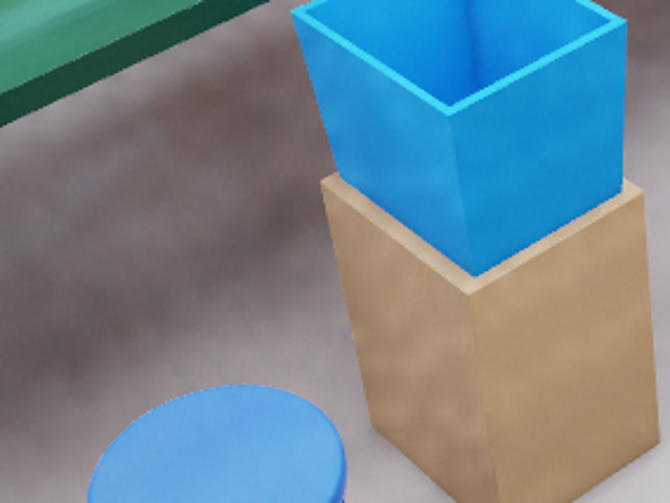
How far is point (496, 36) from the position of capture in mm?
2249

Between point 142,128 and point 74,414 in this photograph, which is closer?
point 74,414

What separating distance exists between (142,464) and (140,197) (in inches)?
48.35

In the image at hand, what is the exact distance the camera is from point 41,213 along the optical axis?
10.244 ft

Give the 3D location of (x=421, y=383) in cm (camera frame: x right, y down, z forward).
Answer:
(11.4, 17.5, 232.7)

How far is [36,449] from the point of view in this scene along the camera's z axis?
2.654m

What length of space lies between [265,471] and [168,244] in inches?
45.02

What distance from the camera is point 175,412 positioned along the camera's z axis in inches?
78.44

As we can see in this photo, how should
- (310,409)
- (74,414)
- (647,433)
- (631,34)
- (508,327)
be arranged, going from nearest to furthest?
(310,409) < (508,327) < (647,433) < (74,414) < (631,34)

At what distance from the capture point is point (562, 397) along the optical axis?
2.266 m

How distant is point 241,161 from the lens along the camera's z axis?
10.331 feet

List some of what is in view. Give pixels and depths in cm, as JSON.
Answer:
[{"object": "stool", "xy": [166, 492], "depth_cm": 189.7}, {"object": "carton", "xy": [557, 388], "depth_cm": 225.2}, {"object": "blue crate", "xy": [475, 69], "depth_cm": 232.7}]

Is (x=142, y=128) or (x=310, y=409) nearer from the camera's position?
(x=310, y=409)

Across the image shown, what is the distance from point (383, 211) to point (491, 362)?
0.238 metres

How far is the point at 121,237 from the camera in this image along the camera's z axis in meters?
3.031

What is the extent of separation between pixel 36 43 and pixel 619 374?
0.860 metres

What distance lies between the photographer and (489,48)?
2.276 metres

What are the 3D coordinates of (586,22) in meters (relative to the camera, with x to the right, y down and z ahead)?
(0.296, -0.271, 2.064)
